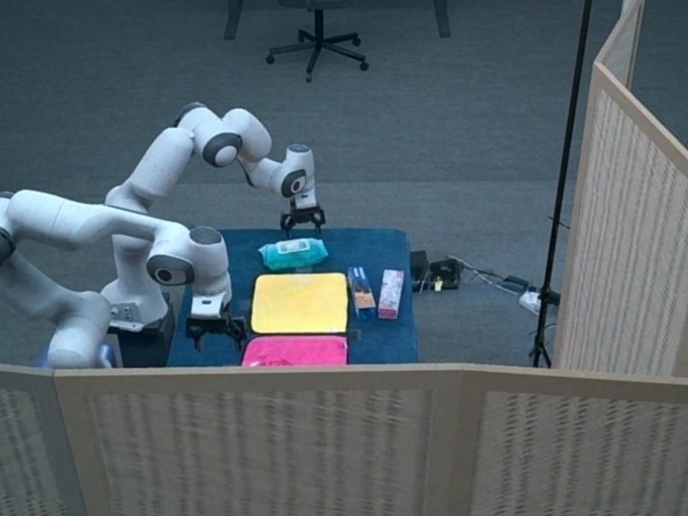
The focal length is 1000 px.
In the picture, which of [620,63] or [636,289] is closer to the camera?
[636,289]

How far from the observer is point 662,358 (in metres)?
2.034

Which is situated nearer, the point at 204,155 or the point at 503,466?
the point at 503,466

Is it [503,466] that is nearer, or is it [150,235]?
[503,466]

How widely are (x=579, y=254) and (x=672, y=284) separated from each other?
446 mm

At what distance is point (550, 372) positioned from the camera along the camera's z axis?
4.484ft

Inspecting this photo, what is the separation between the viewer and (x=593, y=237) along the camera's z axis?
7.535ft

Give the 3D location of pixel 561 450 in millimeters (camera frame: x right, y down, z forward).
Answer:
(318, 281, 1454)

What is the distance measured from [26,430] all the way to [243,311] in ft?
5.129

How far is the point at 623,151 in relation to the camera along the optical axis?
6.837 ft

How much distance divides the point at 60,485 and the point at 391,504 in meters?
0.506

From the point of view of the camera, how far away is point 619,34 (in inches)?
91.32

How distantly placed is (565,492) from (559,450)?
0.093m

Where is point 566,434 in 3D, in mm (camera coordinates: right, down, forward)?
(320, 254, 1433)

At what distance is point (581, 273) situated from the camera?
2390 mm

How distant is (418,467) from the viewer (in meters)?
1.494

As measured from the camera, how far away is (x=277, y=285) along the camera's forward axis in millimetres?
3111
